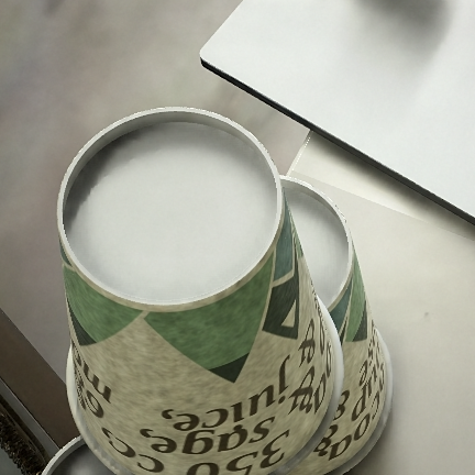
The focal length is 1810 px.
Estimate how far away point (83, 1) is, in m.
1.845
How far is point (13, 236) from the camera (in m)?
1.723
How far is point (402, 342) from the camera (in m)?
0.715
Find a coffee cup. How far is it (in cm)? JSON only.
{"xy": [217, 253], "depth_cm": 48.7}
